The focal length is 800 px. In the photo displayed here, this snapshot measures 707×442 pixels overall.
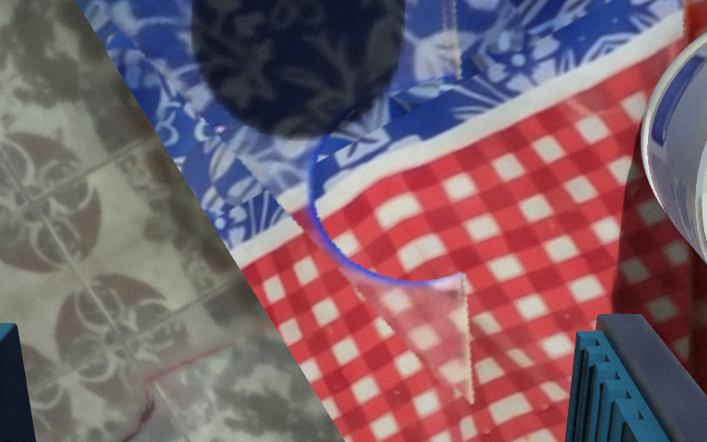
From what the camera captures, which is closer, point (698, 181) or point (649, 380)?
point (649, 380)

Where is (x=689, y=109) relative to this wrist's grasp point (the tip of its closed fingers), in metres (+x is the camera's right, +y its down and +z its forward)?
(0.098, -0.053, 0.107)

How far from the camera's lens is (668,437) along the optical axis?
0.268 ft

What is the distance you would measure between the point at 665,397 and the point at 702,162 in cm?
12.5

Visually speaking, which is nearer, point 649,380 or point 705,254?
point 649,380

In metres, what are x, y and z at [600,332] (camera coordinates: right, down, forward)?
(0.032, 0.014, 0.103)

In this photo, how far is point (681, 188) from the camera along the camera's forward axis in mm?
213

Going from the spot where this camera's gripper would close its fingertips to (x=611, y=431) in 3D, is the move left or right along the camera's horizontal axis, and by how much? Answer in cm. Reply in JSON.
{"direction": "right", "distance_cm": 3.6}

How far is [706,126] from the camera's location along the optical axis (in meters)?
0.20

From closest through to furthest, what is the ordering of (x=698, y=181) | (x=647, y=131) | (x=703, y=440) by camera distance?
(x=703, y=440)
(x=698, y=181)
(x=647, y=131)

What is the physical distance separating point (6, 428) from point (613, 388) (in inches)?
2.94

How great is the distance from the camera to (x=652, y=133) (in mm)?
247

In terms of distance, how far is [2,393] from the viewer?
101mm

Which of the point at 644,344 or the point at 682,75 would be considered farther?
the point at 682,75

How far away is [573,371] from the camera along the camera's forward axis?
0.345 feet

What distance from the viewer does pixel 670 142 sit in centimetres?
22.5

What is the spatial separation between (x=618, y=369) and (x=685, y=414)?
12mm

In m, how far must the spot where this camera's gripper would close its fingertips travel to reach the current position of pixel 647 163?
0.19

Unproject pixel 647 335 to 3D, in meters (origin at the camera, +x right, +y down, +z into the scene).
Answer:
(0.037, 0.014, 0.100)

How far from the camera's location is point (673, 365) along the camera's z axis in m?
0.09

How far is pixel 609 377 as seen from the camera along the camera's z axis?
0.10m

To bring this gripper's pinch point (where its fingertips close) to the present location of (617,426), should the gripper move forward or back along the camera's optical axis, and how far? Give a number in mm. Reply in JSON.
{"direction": "back", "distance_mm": 21}

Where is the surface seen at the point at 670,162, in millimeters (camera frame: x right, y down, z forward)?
(88, -16, 223)

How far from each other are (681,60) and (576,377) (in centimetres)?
18.3

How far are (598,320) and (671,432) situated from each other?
0.03 meters

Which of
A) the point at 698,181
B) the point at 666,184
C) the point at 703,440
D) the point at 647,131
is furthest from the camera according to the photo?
the point at 647,131
